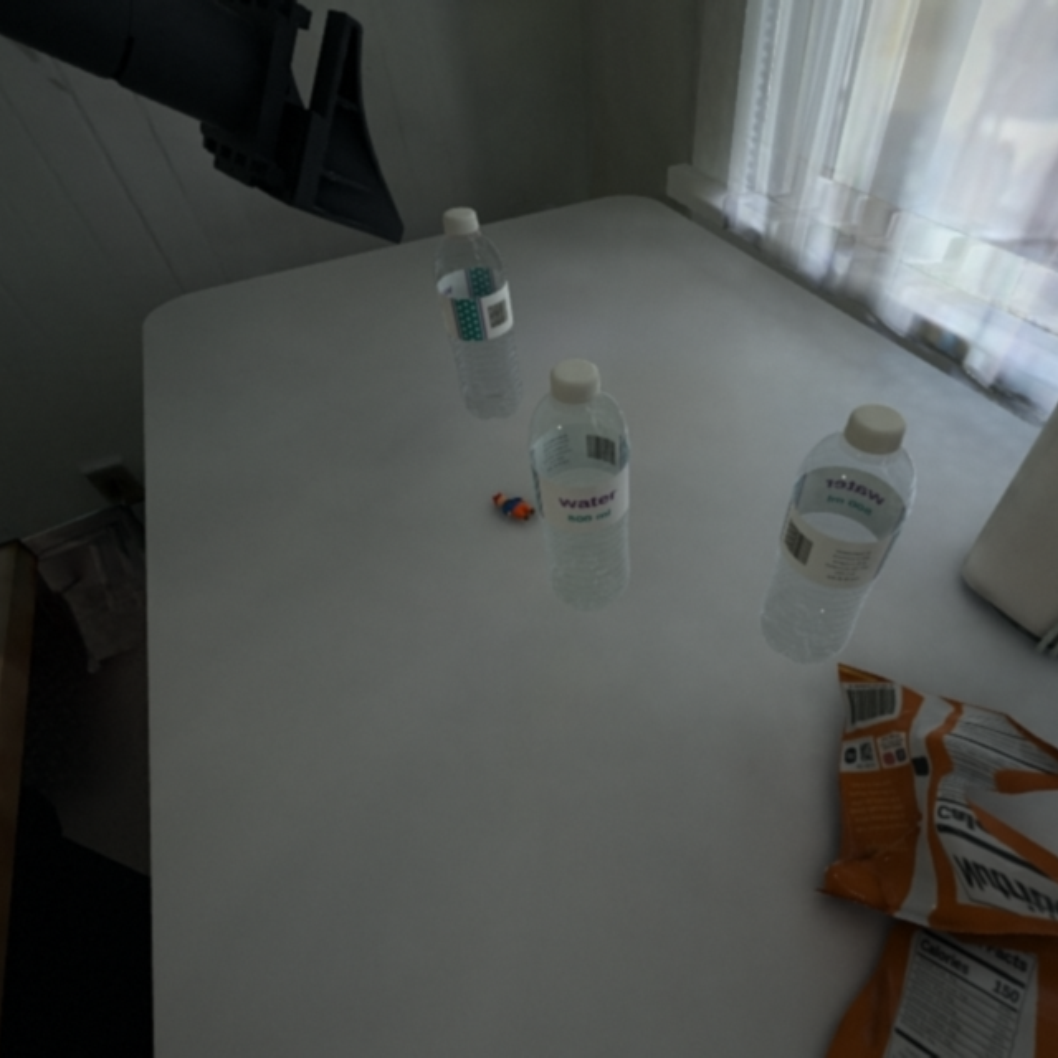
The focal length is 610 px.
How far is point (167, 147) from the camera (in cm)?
101.8
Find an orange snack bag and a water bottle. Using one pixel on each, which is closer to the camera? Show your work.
Orange snack bag: at (903, 824), depth ≈ 32.8 cm
Water bottle: at (582, 544), depth ≈ 40.5 cm
Comparison: 32.8 < 40.5
Closer to the camera: orange snack bag
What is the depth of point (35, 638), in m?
1.412
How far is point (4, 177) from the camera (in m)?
0.949
